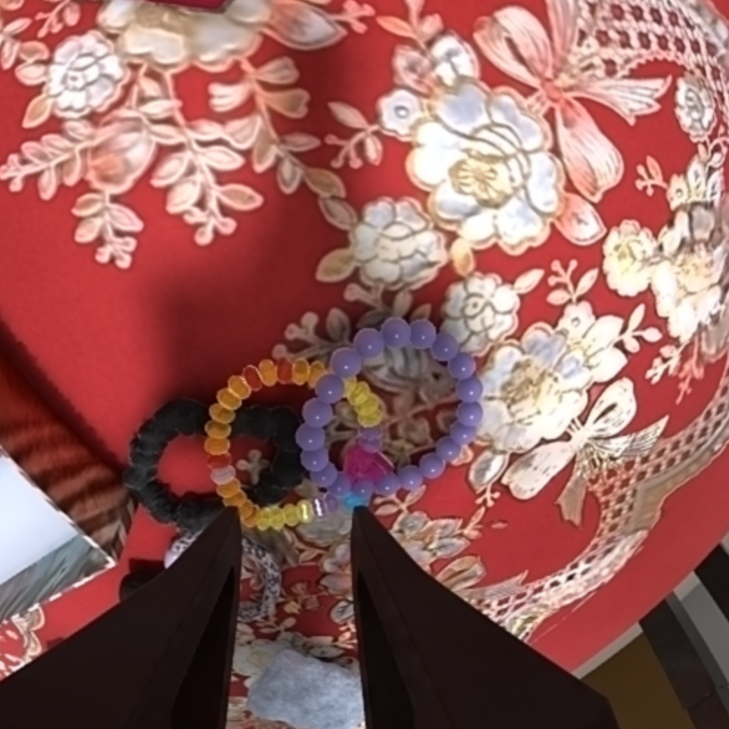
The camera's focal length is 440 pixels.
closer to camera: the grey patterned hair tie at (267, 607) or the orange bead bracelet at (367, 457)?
Pretty sure it's the orange bead bracelet.
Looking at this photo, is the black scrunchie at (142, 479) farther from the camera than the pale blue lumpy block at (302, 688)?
nope
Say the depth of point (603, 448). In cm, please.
Depth: 18.3 cm.
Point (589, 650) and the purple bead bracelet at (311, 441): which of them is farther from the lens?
It would be point (589, 650).
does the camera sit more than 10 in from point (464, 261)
nope
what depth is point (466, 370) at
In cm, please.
About 14.6 cm.
